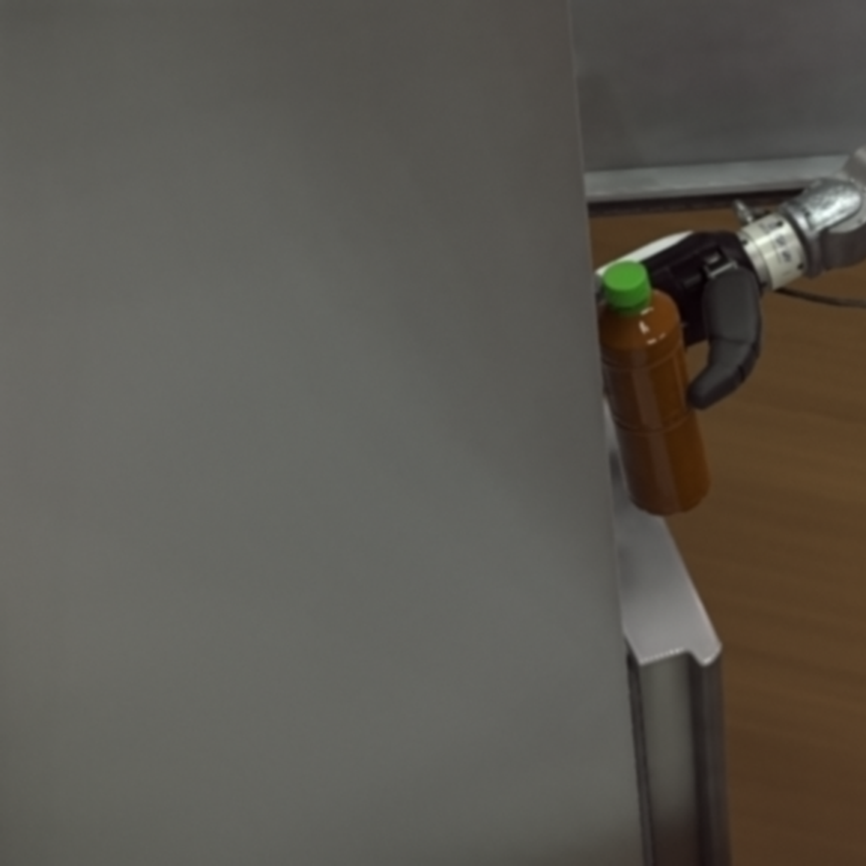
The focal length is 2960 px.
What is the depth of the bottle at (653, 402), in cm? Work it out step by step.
Real span ≈ 5.5 cm
Edges: (609, 412), (685, 396)
Span in pixels = √((685 − 609)² + (412 − 396)²) = 78 px
Depth = focal length × real span / span in pixels = 2960 × 5.5 / 78 = 208.7 cm
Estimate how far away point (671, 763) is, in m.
2.186
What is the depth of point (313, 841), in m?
2.097
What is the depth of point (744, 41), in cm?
228.4
